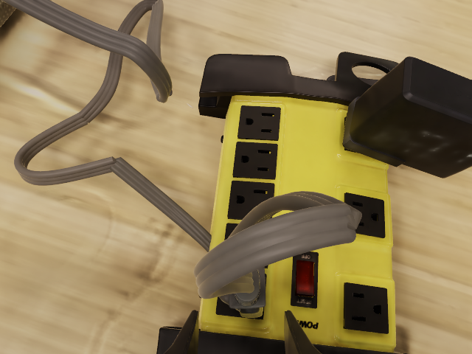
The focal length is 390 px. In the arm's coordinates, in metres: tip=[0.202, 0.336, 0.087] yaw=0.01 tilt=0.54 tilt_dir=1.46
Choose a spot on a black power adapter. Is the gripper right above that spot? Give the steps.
Black power adapter: pixel (392, 122)
Spot straight below the gripper: (234, 323)
Error right in the image ≈ 0.087 m
Error up in the image ≈ 0.106 m
Image right, in the arm's axes = (cos(yaw), sin(yaw)) = (cos(0.01), sin(0.01)) = (1.000, 0.010)
Image up, in the arm's axes = (-sin(yaw), cos(yaw)) = (-0.010, 1.000)
Move = error right · image right + error up · image up = 0.087 · (1.000, 0.010) + 0.106 · (-0.010, 1.000) = (0.086, 0.107) m
New position = tip + move = (0.202, 0.336) + (0.086, 0.107) = (0.288, 0.443) m
Distance to move = √(0.086² + 0.107²) = 0.137 m
Lined up (within 0.02 m)? 0.137 ≥ 0.02, so no
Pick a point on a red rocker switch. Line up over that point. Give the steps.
Red rocker switch: pixel (304, 276)
Spot straight below the gripper: (234, 323)
Error right in the image ≈ 0.041 m
Error up in the image ≈ 0.026 m
Image right, in the arm's axes = (cos(yaw), sin(yaw)) = (cos(0.01), sin(0.01)) = (1.000, 0.010)
Image up, in the arm's axes = (-sin(yaw), cos(yaw)) = (-0.010, 1.000)
Move = error right · image right + error up · image up = 0.041 · (1.000, 0.010) + 0.026 · (-0.010, 1.000) = (0.041, 0.026) m
New position = tip + move = (0.202, 0.336) + (0.041, 0.026) = (0.243, 0.362) m
Distance to move = √(0.041² + 0.026²) = 0.049 m
Lined up before moving (within 0.02 m)? 0.049 ≥ 0.02, so no
